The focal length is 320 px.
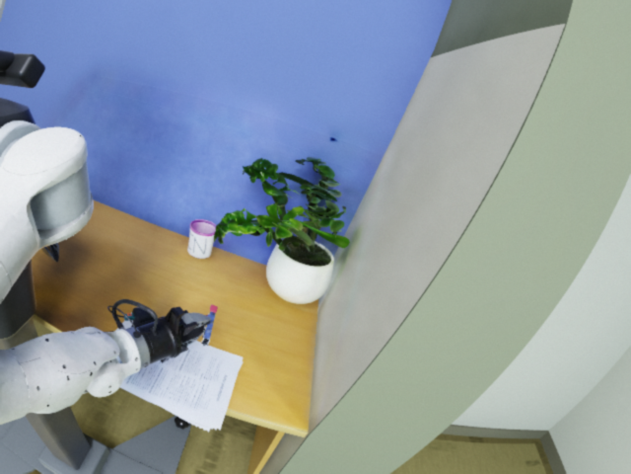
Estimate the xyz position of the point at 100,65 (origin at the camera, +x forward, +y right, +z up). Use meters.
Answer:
(0.817, -0.746, 0.592)

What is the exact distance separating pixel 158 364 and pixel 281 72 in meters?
0.810

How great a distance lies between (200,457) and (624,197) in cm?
208.3

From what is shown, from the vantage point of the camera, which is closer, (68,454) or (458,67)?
(458,67)

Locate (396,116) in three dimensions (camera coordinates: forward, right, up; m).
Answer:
(0.849, 0.233, 0.345)

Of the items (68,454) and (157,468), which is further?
(157,468)

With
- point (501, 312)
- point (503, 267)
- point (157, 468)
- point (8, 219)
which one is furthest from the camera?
point (157, 468)

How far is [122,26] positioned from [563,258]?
4.250ft

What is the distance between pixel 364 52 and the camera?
2.566 feet

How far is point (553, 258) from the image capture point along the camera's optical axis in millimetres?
359

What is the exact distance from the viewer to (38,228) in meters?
0.289

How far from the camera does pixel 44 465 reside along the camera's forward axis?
0.633 m

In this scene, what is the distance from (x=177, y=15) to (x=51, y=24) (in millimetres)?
622

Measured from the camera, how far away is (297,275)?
85.3 centimetres

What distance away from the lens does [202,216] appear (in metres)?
1.018

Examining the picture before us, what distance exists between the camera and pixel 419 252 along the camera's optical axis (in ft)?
1.494

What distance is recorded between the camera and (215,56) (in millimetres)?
807

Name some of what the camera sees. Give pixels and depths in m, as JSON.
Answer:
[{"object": "white plant pot", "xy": [297, 280], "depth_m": 0.857}, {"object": "purple-rimmed container", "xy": [197, 243], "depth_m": 0.942}]
